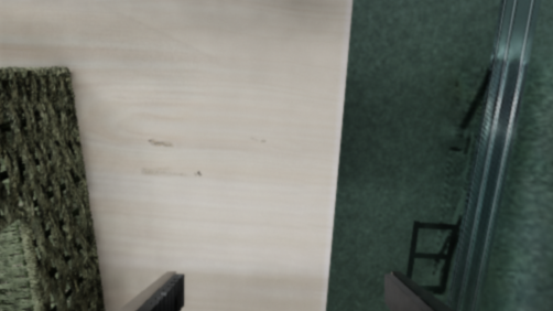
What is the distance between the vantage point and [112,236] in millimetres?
323

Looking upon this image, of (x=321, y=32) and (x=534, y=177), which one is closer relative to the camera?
(x=321, y=32)

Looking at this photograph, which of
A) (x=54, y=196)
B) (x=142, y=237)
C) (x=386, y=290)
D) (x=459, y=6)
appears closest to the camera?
(x=386, y=290)

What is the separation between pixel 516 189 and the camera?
0.95 m

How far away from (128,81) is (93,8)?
0.200 ft

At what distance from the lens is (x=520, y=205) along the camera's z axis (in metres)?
0.96

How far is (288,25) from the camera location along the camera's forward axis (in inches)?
11.49

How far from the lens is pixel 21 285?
1.060 feet

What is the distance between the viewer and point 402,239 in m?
0.98

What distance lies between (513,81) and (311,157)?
0.81m

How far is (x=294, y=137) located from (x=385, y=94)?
66.9cm

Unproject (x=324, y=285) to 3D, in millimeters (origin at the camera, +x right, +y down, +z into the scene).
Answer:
(44, 118, 331)

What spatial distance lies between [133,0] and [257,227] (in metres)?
0.21

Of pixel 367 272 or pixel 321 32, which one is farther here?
pixel 367 272

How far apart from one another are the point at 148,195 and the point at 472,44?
0.88 meters

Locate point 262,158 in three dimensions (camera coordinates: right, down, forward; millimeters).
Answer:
(-12, 2, 311)

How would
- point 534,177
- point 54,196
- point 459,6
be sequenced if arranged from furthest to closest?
point 534,177, point 459,6, point 54,196

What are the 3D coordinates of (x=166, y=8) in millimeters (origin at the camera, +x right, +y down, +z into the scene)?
(-87, -116, 289)

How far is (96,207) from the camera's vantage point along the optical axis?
318 millimetres

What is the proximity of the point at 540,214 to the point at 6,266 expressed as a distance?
45.00 inches

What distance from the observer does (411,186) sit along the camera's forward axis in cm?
95.4

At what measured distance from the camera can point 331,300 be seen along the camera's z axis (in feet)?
3.33

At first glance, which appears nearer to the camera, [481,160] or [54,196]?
[54,196]
